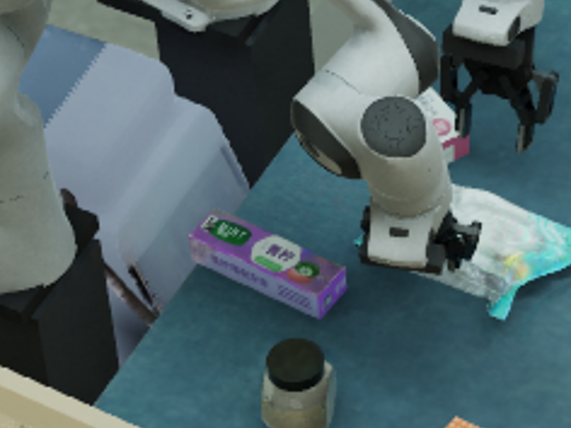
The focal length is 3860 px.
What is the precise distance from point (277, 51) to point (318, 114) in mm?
718

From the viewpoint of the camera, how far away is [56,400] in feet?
10.218

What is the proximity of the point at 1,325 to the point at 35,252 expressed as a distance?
0.383ft

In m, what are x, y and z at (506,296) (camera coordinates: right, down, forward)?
(0.253, 0.094, 4.396)

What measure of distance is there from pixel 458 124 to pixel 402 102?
423mm

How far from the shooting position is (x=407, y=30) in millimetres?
4133

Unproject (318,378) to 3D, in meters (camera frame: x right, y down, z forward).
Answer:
(0.036, 0.181, 4.250)

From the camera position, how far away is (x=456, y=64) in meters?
4.447

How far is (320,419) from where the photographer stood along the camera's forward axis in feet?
14.006

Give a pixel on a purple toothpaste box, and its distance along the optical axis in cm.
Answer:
[231,247], 446.2 cm

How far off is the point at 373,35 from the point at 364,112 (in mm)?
110

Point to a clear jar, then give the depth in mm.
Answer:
(298,421), 4263 mm

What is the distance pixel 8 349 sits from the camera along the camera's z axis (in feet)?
14.876

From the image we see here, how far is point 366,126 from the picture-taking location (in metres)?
4.057

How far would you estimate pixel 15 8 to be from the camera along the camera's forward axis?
4157 millimetres

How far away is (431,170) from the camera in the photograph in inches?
161.10
